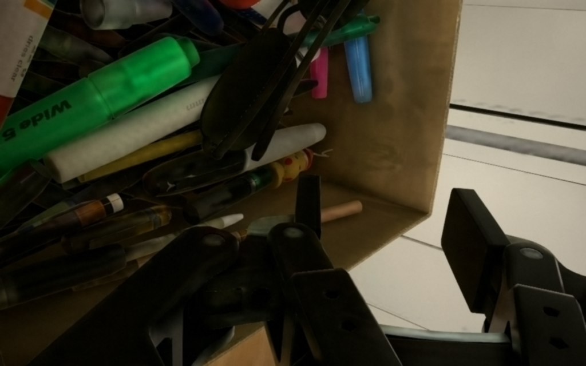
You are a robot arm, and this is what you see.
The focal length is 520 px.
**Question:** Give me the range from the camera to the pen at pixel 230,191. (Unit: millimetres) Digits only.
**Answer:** 255

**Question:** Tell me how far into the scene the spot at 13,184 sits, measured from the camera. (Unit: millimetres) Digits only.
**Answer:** 170

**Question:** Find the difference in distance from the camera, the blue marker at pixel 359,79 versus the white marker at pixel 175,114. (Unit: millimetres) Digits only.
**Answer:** 79

